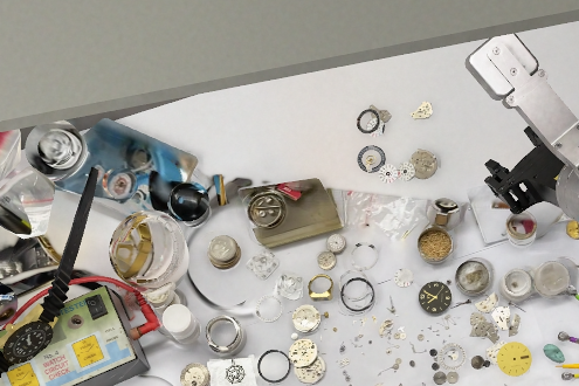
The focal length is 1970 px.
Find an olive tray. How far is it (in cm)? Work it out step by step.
Pixel: (283, 218)
Endpoints: (249, 220), (330, 199)
Apparent span = √((330 - 249)² + (220 - 199)²) = 84 px
Actual span ≈ 7.6 cm
Depth = focal length × actual span / apparent span = 1970 × 7.6 / 84 = 178.2 cm
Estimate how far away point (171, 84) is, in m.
1.27
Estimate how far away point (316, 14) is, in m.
1.27
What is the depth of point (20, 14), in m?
1.29
